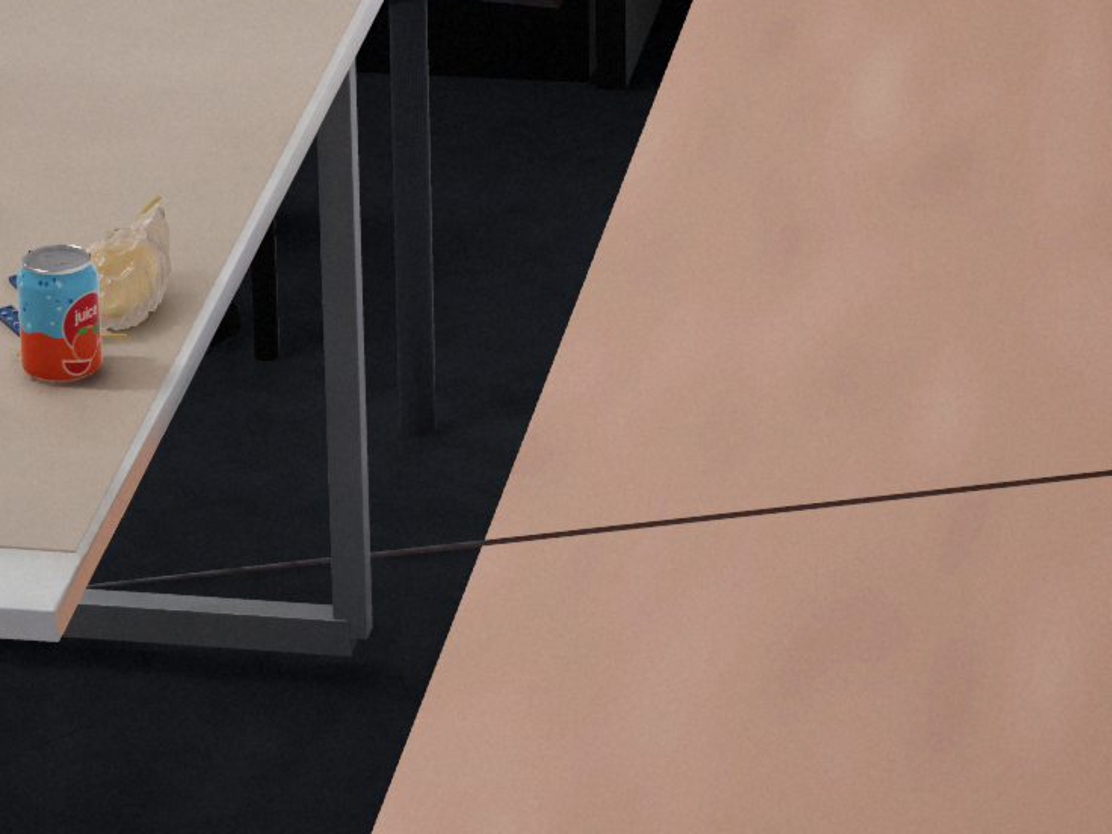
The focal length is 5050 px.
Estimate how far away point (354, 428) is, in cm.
490.7
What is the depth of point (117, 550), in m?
5.284
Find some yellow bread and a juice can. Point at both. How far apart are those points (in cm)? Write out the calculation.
Yellow bread: at (126, 268), depth ≈ 389.8 cm
Juice can: at (70, 334), depth ≈ 379.4 cm
Offset across the image ≈ 6.2 cm
Depth offset = 389.8 - 379.4 = 10.4 cm
Straight-line distance = √(offset across the image² + depth offset²) = √(6.2² + 10.4²) = 12.1 cm
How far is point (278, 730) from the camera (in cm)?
491.2
